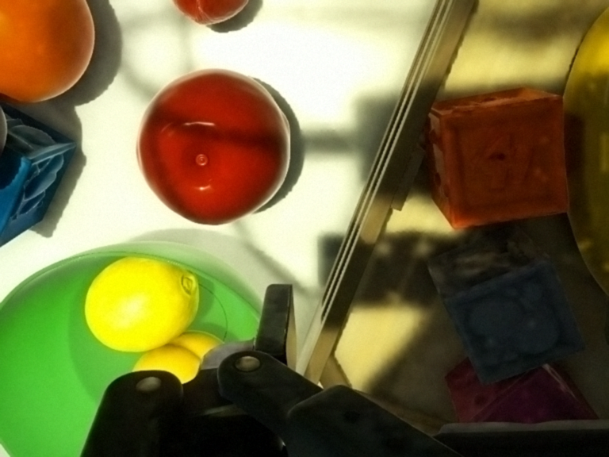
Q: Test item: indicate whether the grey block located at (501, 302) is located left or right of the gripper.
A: right
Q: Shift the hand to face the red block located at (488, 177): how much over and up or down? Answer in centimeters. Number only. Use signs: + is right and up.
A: [4.3, 0.8]
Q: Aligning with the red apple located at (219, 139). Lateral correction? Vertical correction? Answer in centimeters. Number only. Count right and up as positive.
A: [-7.9, 2.8]
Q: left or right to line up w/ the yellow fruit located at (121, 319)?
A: left
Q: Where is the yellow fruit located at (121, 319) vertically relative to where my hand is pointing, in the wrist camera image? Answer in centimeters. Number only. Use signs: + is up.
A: -6.6
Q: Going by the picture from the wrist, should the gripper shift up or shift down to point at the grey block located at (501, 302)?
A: down
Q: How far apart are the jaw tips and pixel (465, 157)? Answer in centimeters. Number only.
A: 10.8
